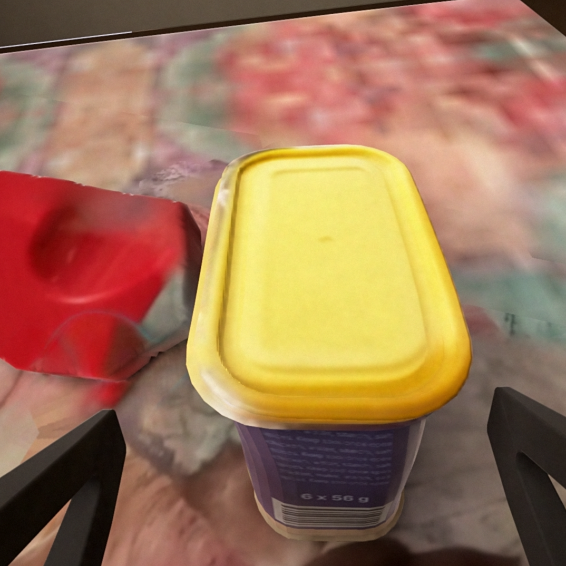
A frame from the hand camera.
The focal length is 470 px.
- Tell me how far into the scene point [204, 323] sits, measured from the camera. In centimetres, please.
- about 10.8 cm
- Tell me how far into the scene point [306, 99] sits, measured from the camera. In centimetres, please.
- about 36.5 cm
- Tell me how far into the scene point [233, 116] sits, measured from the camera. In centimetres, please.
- about 35.6 cm
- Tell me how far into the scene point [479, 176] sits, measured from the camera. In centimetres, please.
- about 29.3 cm
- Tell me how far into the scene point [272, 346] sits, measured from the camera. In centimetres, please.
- about 10.3 cm
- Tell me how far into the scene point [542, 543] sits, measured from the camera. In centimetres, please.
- about 8.8 cm
